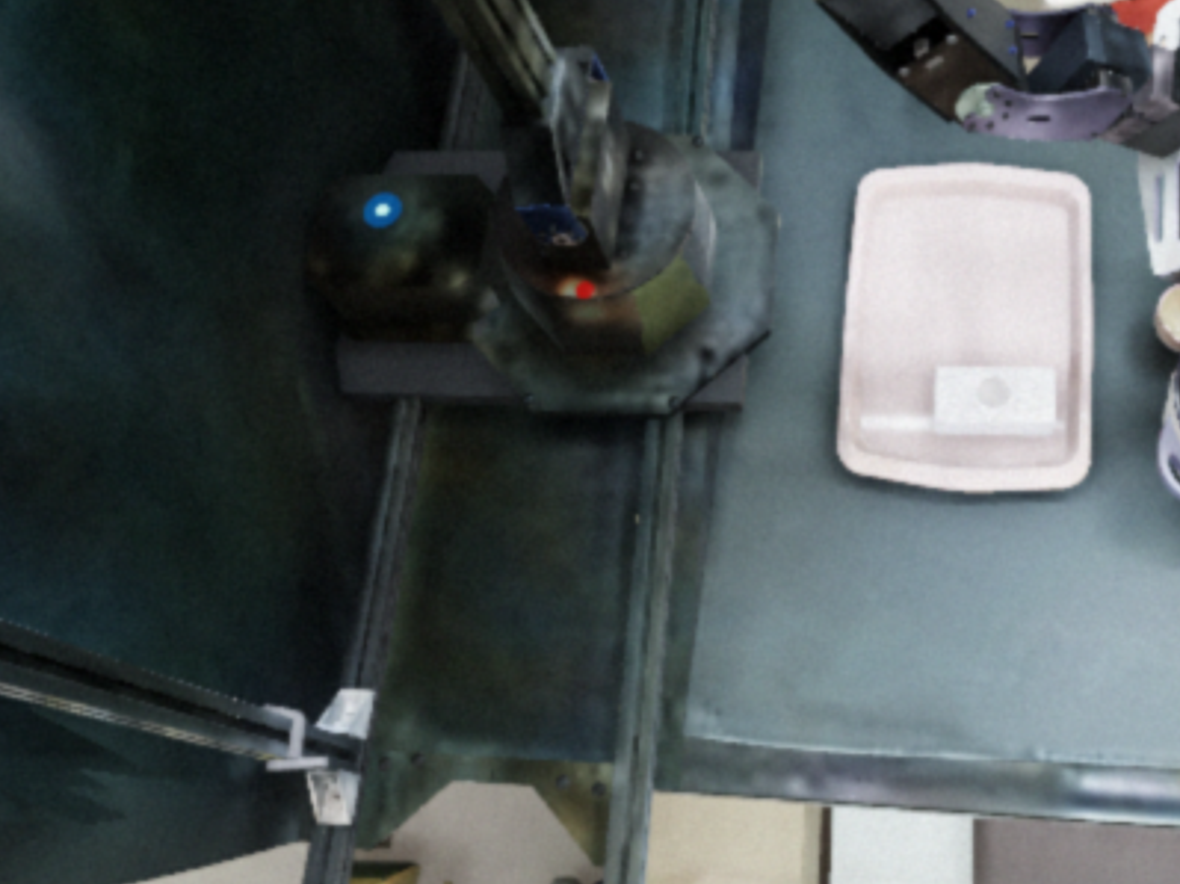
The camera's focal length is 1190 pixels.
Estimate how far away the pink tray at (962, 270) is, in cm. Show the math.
True size ~ 15.0 cm
Edge pixels: (846, 326), (1091, 326)
Size in the image = 1091 - 846 = 245 px
Distance = focal length * true size / size in the image = 1190 * 15.0 / 245 = 72.9 cm
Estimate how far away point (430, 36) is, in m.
0.841
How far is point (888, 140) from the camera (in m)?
0.819
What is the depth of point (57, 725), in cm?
48.3
